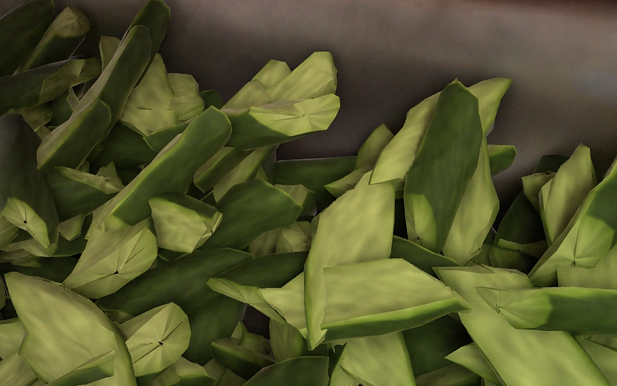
Tell me the distance from the viewpoint to pixel [430, 234]. 8.7 inches
what is distance between pixel [430, 234] and pixel [438, 72] 2.5 inches
Camera-to-pixel [31, 273] range? 11.0 inches
What is the direct line distance between pixel [31, 273] and pixel [550, 157]? 6.5 inches
What depth does the camera see pixel [438, 72] at? 10.4 inches
what is distance of pixel [271, 222] to the camera 9.3 inches
